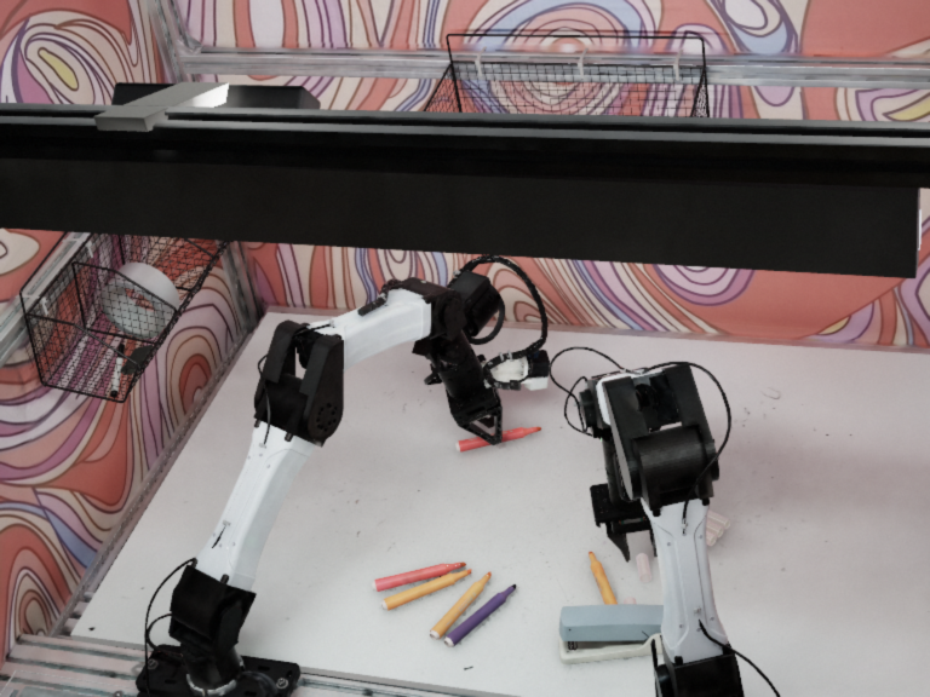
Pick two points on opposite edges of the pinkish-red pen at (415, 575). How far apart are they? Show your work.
True size ~ 12.4 cm
Edge pixels: (371, 586), (466, 564)
Size in the image = sqrt((466 - 371)**2 + (586 - 564)**2) = 98 px
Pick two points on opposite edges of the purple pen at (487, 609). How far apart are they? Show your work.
True size ~ 12.2 cm
Edge pixels: (445, 644), (516, 585)
Size in the image = sqrt((516 - 445)**2 + (644 - 585)**2) = 92 px
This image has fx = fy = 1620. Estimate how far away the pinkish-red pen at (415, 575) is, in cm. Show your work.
Depth = focal length * true size / size in the image = 1620 * 12.4 / 98 = 205.0 cm
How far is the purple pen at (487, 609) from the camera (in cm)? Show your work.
Depth = focal length * true size / size in the image = 1620 * 12.2 / 92 = 214.8 cm
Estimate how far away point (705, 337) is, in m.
2.42
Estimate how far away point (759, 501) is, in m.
2.11
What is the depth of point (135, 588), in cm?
215.5
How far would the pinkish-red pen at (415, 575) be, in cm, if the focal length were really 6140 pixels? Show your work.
Depth = focal length * true size / size in the image = 6140 * 12.4 / 98 = 776.9 cm
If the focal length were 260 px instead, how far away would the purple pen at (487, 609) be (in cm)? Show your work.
Depth = focal length * true size / size in the image = 260 * 12.2 / 92 = 34.5 cm
